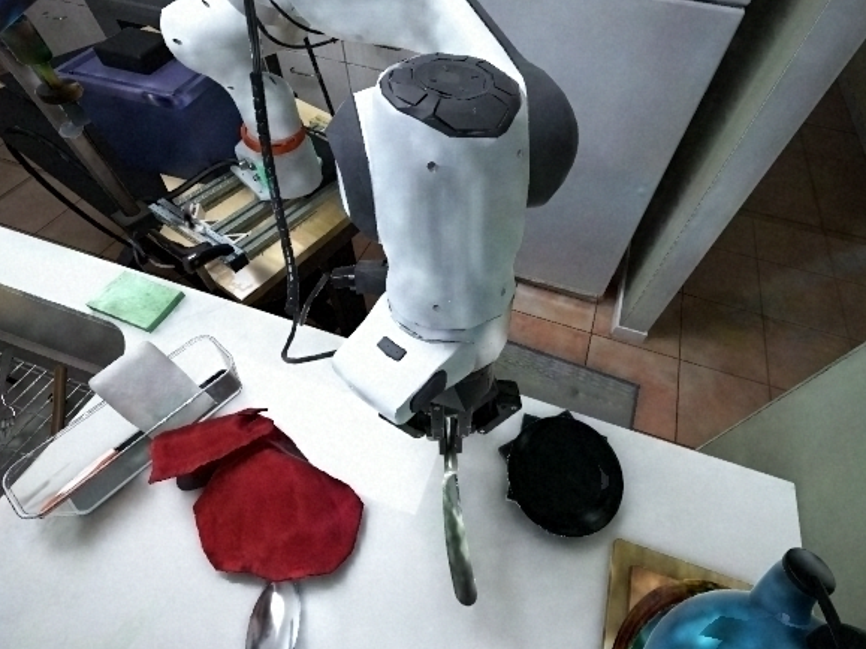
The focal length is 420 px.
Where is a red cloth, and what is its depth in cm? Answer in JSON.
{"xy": [274, 507], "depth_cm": 44.0}
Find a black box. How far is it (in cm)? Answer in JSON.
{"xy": [129, 42], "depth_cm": 90.2}
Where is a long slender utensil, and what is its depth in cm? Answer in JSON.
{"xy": [458, 576], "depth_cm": 38.3}
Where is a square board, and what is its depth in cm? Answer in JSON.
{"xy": [634, 591], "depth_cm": 41.9}
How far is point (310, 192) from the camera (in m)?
0.997
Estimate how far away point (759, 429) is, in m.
0.615
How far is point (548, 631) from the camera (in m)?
0.419
